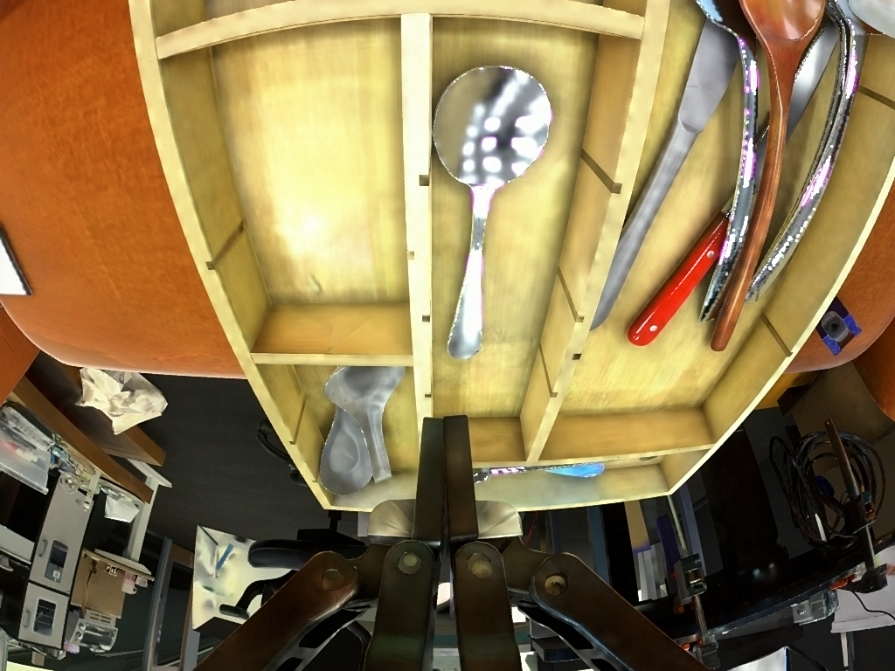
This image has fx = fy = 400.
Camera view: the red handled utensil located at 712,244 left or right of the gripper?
right

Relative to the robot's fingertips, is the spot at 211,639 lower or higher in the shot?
lower

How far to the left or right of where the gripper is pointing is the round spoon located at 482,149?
13 mm right

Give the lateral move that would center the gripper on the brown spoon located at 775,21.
115 mm right

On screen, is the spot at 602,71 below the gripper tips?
no

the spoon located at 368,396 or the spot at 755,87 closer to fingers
the spoon located at 368,396

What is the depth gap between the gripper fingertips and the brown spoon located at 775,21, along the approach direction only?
about 65 mm

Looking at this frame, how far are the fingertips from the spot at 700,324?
about 173 mm

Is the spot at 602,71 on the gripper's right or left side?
right

